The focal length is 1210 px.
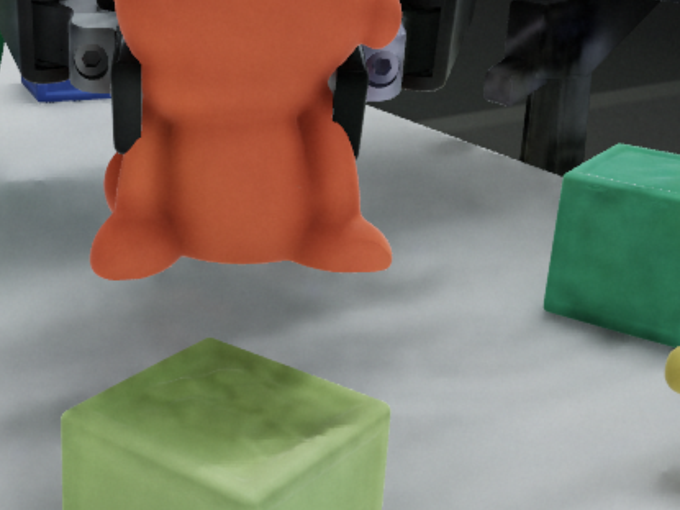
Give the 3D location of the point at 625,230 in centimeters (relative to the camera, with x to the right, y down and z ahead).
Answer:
(9.9, -0.9, 44.7)

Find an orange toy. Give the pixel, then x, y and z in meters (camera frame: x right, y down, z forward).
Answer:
(266, 30), at (-0.015, -0.044, 0.239)

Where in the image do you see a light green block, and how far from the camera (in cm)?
(217,438), 25.8 cm

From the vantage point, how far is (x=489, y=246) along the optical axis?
1.752 feet

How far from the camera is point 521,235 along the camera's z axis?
1.804ft

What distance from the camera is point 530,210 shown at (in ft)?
1.909

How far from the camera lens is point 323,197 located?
0.862 feet

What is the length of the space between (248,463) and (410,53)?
110 millimetres

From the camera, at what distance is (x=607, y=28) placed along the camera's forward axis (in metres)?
0.696

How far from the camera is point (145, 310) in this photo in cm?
44.7

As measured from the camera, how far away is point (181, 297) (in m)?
0.461

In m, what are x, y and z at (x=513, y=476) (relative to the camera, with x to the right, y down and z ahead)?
(0.049, 0.064, 0.359)

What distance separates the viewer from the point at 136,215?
25.9cm
